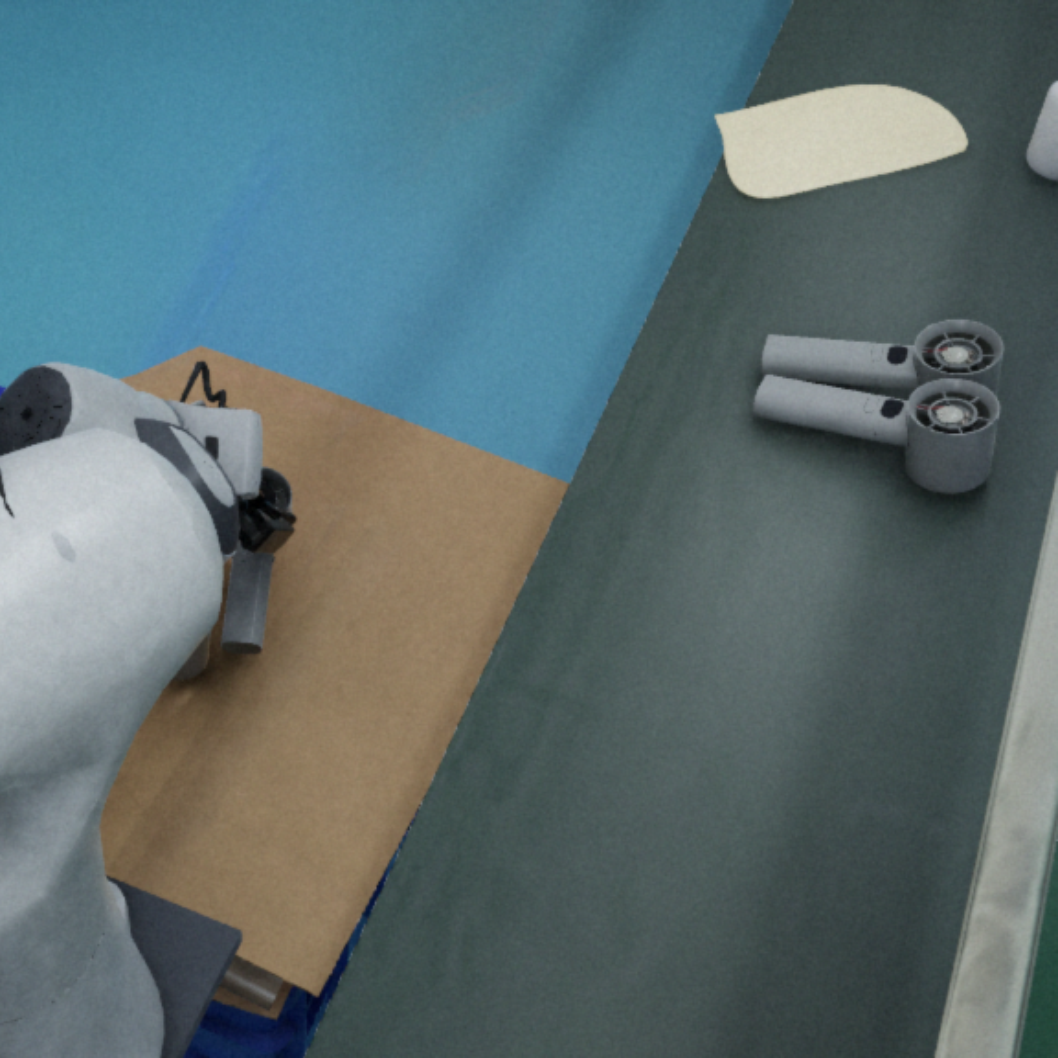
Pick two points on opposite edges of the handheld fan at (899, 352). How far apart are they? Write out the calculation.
Actual size ≈ 15.9 cm
Endpoints: (765, 343), (1002, 359)
Size in pixels = √((1002 - 765)² + (359 - 343)²) = 238 px
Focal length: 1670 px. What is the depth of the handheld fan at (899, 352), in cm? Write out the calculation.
Distance = focal length × actual size / size in pixels = 1670 × 15.9 / 238 = 111.6 cm
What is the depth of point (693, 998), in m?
0.891
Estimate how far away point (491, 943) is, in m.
0.914
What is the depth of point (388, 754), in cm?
136.5
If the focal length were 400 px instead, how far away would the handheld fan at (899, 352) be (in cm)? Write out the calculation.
Distance = focal length × actual size / size in pixels = 400 × 15.9 / 238 = 26.7 cm
